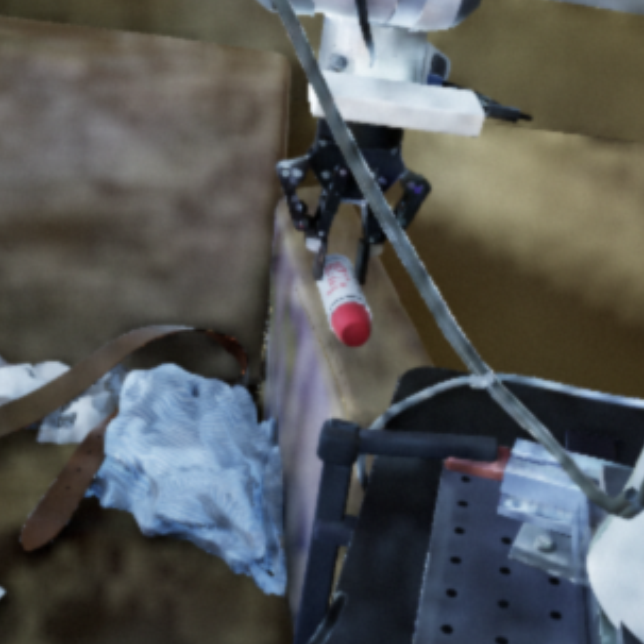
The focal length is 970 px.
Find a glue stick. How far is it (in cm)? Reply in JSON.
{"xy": [356, 326], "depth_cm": 77.1}
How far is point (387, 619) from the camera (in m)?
0.467
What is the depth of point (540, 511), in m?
0.539
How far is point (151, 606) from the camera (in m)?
0.853
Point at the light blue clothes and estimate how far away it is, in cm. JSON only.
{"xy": [158, 462], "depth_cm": 93.9}
